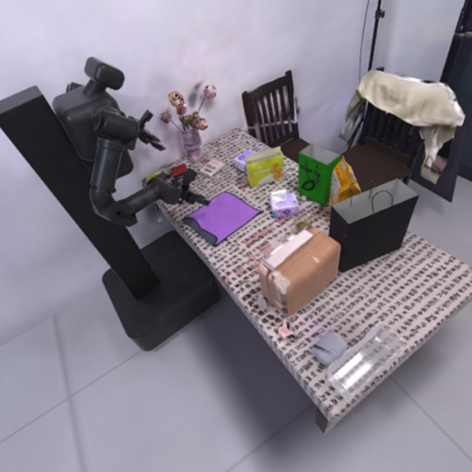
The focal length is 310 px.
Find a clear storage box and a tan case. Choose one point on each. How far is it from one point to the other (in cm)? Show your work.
Clear storage box: at (375, 356), depth ≈ 103.7 cm
Tan case: at (282, 282), depth ≈ 104.9 cm
Offset across the image ≈ 39.3 cm
Depth offset = 104.9 - 103.7 = 1.2 cm
Straight-line distance = √(offset across the image² + depth offset²) = √(39.3² + 1.2²) = 39.3 cm
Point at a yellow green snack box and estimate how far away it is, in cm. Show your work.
Pixel: (265, 172)
Edges: (246, 172), (283, 161)
Span in the image = √((283 - 246)² + (172 - 161)²) = 39 px
Real span ≈ 20.3 cm
Distance = focal length · real span / span in the image = 310 · 20.3 / 39 = 161.4 cm
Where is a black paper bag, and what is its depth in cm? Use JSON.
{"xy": [389, 204], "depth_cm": 123.2}
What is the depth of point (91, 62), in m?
1.160
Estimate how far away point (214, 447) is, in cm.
157.7
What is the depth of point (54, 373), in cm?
203.8
